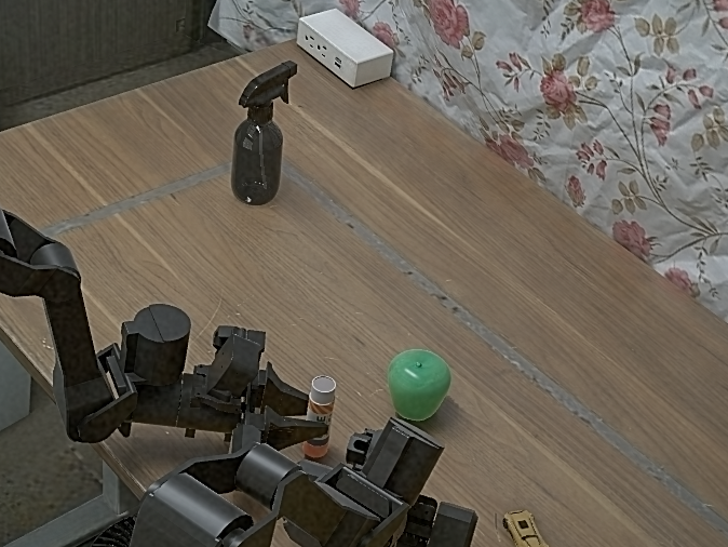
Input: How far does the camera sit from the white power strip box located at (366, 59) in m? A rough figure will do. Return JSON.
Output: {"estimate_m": 2.2}
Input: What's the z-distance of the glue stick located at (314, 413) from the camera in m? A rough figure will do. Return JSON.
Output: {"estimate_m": 1.6}
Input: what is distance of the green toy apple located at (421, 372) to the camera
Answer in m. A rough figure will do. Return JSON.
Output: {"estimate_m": 1.6}
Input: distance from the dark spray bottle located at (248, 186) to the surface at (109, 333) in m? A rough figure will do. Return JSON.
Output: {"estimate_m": 0.3}
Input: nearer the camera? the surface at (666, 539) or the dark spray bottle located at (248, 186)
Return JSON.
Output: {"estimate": "surface at (666, 539)"}
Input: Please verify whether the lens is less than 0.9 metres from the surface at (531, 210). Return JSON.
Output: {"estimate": false}
